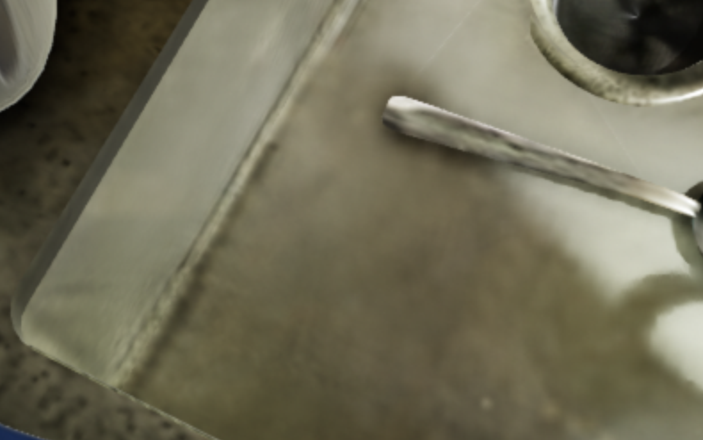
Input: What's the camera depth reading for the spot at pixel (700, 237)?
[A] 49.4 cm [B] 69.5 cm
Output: [A]
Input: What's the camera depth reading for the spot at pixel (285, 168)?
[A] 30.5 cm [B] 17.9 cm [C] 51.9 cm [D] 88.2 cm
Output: [C]
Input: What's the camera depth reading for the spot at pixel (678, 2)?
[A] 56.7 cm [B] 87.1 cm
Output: [A]
